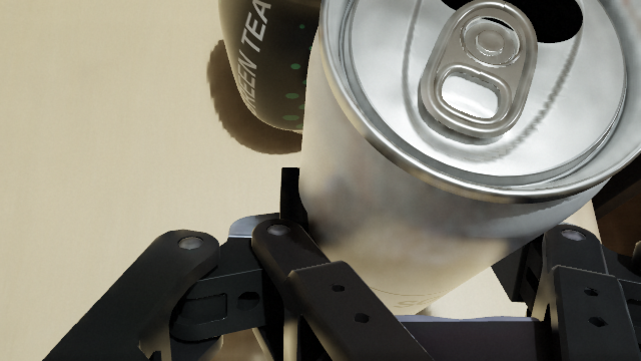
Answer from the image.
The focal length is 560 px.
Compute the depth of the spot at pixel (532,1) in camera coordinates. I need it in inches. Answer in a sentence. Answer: The camera sees the spot at pixel (532,1) at a depth of 4.1 in.
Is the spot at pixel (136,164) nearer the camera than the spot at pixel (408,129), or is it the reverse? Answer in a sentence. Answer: For the spot at pixel (136,164) versus the spot at pixel (408,129), closer to the camera is the spot at pixel (408,129).
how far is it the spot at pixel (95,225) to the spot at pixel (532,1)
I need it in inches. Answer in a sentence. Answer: A string stretched from the spot at pixel (95,225) to the spot at pixel (532,1) would measure 7.6 in.
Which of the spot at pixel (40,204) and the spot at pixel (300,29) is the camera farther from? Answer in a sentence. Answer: From the camera's viewpoint, the farther of the spot at pixel (40,204) and the spot at pixel (300,29) is the spot at pixel (40,204).
